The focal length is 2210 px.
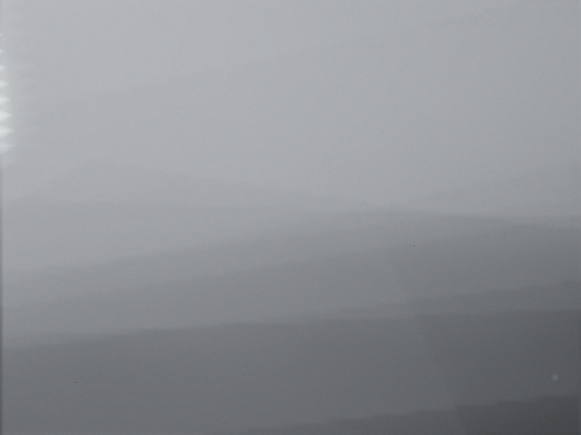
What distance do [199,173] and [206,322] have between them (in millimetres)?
236

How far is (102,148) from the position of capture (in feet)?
7.071

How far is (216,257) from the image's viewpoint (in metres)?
2.295

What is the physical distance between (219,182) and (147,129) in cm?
10.8

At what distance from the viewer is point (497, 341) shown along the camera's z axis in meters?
2.450

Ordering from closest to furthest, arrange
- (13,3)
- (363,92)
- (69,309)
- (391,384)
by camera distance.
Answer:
(13,3)
(363,92)
(69,309)
(391,384)

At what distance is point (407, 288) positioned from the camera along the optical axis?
236.4 centimetres

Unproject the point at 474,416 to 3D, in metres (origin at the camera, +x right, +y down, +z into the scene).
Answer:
(0.212, 0.230, 2.551)

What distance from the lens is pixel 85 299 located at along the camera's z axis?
7.628 ft

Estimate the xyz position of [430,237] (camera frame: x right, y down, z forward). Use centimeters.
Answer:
(14.6, 2.0, 230.4)

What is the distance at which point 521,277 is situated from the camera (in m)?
2.370

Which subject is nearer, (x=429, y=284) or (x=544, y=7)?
(x=544, y=7)

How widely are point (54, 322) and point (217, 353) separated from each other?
0.188 meters

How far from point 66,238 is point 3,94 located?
0.218 meters

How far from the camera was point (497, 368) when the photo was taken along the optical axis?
8.159 feet

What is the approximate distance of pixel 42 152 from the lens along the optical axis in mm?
2152

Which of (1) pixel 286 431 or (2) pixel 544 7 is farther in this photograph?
(1) pixel 286 431

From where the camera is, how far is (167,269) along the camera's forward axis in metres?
2.302

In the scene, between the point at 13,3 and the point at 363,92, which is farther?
the point at 363,92

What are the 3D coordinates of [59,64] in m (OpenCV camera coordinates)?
(-0.216, -0.144, 2.065)

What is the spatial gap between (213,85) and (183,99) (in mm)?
34

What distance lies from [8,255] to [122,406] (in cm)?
29.2

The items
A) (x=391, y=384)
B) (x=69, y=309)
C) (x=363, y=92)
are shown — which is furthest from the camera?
(x=391, y=384)
